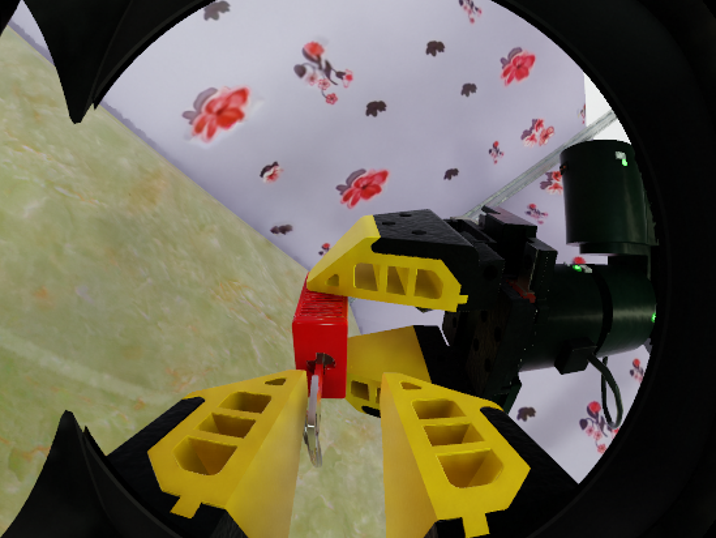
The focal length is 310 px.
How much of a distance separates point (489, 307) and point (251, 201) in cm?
55.2

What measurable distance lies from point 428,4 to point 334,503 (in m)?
0.772

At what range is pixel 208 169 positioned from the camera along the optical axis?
491mm

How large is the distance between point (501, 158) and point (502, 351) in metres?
0.750

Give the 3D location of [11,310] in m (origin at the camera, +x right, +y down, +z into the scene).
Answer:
(-0.244, 0.029, 0.116)

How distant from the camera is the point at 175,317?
280 mm

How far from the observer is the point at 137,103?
14.00 inches

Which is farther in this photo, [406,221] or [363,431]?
[363,431]

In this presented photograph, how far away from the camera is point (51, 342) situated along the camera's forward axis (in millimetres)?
140

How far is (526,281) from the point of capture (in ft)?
0.357

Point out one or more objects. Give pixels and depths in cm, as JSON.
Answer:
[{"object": "grey key", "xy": [313, 435], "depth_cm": 8.2}]

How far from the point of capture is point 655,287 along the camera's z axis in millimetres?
131

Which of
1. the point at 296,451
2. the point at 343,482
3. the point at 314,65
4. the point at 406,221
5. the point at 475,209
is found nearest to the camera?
the point at 296,451

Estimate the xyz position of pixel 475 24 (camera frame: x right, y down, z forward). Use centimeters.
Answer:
(23.4, -47.1, 43.7)

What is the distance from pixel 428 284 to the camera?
0.121m

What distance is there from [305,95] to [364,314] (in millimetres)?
581

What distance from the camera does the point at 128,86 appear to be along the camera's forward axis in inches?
12.96

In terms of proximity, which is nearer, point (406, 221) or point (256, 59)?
point (406, 221)
